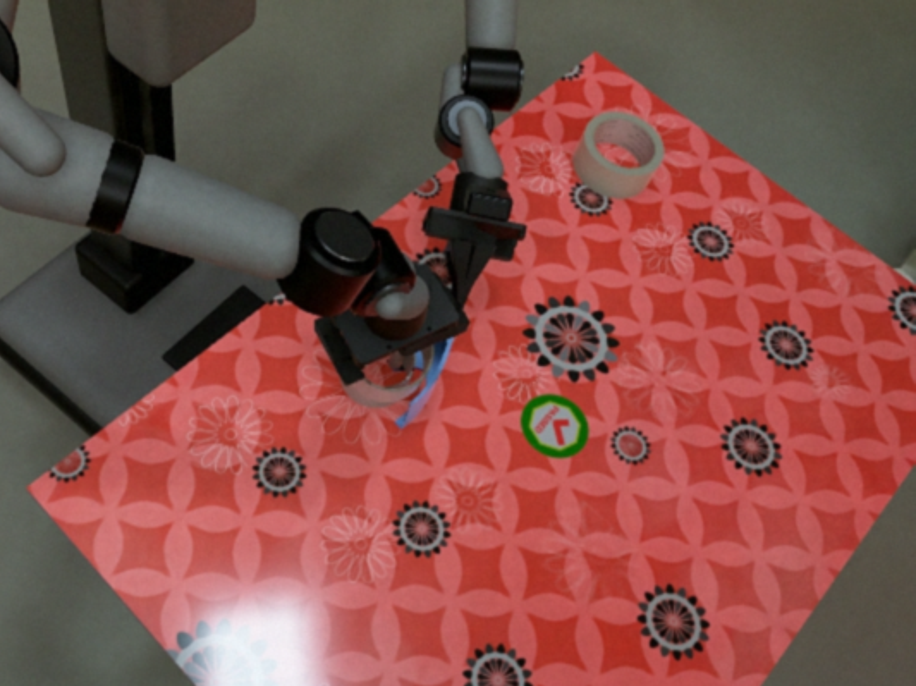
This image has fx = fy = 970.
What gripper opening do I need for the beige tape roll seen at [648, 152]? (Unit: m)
0.10
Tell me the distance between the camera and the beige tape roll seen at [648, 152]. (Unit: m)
1.20
